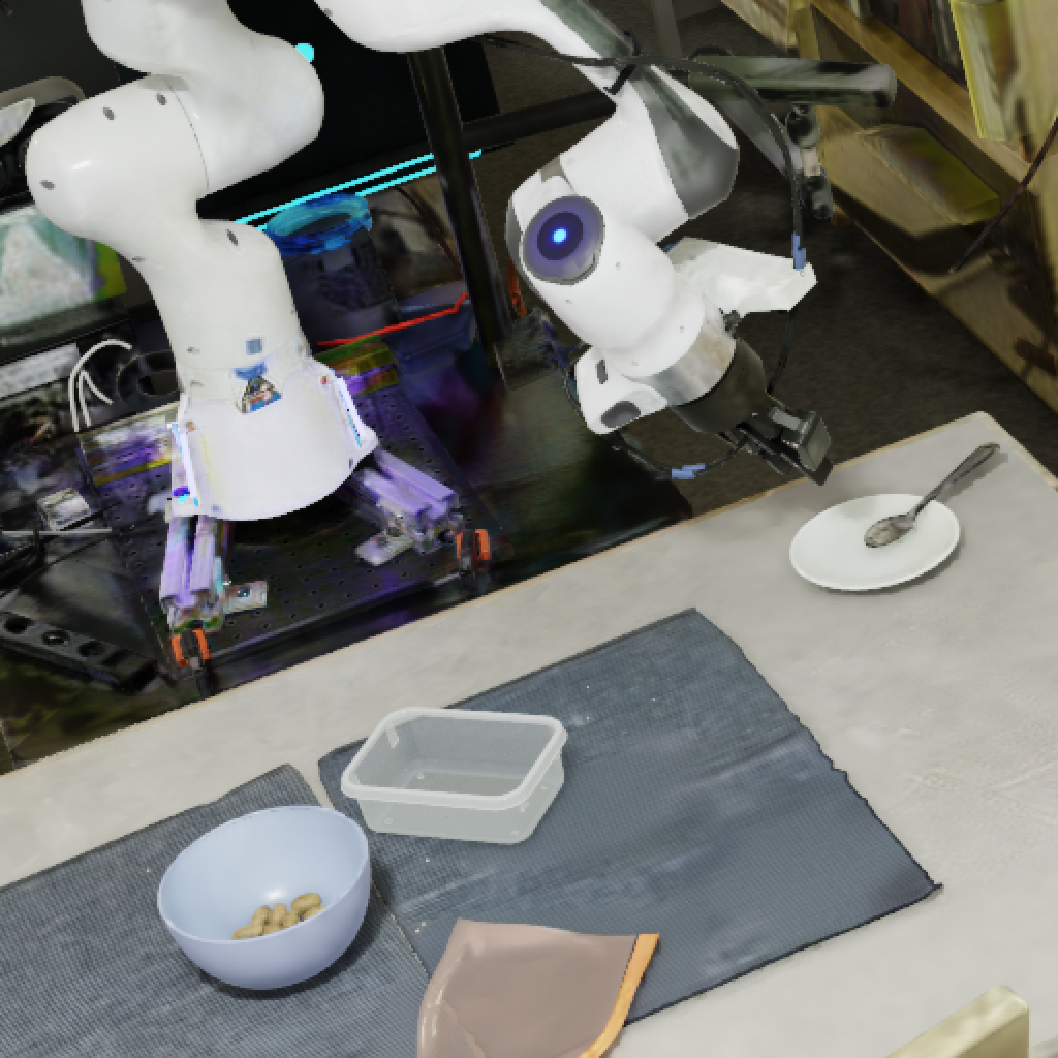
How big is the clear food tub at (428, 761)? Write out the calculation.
Actual span: about 16.1 cm
Opposite edges: (347, 766), (563, 782)
Apparent span = sqrt((563 - 347)^2 + (782 - 766)^2) = 217 px
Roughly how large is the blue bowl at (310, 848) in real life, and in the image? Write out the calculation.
Actual span: about 14.9 cm
Opposite edges: (178, 944), (367, 849)
Apparent span = sqrt((367 - 178)^2 + (944 - 849)^2) = 212 px
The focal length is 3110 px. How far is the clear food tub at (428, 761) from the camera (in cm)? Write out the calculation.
Depth = focal length * actual span / apparent span = 3110 * 16.1 / 217 = 230.7 cm
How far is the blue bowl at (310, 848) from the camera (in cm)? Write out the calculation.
Depth = focal length * actual span / apparent span = 3110 * 14.9 / 212 = 218.6 cm
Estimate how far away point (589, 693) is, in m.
2.420
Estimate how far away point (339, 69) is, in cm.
307.9
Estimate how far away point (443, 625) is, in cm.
255.6
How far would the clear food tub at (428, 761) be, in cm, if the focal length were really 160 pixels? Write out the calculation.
Depth = focal length * actual span / apparent span = 160 * 16.1 / 217 = 11.9 cm
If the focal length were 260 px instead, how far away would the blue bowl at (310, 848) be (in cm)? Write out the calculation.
Depth = focal length * actual span / apparent span = 260 * 14.9 / 212 = 18.3 cm
